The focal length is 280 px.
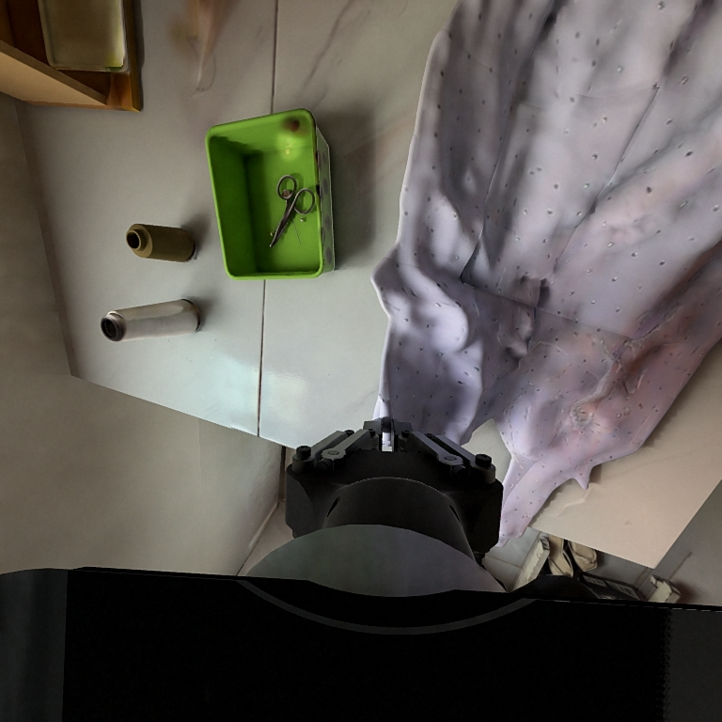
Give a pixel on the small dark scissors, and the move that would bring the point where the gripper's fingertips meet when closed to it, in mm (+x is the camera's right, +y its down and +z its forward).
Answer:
(276, 236), offset (-125, -203, 107)

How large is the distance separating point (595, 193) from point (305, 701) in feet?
1.04

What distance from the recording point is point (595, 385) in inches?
10.83

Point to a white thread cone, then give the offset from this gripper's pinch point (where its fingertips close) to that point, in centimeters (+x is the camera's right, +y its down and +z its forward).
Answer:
(164, 316), offset (-28.0, -10.9, 13.1)

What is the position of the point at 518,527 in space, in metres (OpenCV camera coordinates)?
(0.208, 0.221, 0.369)

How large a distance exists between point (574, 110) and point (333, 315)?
0.933 ft

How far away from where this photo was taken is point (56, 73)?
30.3 cm

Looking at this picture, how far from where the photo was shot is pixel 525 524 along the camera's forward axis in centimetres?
36.5

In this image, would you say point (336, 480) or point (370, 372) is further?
point (370, 372)

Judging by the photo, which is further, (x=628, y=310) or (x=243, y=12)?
(x=243, y=12)

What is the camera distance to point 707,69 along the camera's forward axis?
7.22 inches

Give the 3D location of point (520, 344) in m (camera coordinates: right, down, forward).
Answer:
(0.152, -0.016, 0.266)

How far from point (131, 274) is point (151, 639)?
560mm

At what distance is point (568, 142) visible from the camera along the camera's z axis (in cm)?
22.5

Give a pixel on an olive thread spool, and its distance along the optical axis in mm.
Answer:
(156, 244), 335 mm

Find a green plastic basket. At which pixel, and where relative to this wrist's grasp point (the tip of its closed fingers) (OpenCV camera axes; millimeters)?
[266,152], offset (-131, -292, 87)

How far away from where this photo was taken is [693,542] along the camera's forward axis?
1.13 m

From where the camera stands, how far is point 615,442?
0.30 metres

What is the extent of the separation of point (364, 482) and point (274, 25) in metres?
0.44

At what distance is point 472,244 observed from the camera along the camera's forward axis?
0.24m

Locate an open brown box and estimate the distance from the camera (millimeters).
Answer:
(113, 88), 342 millimeters

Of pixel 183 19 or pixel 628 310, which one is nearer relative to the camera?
pixel 628 310
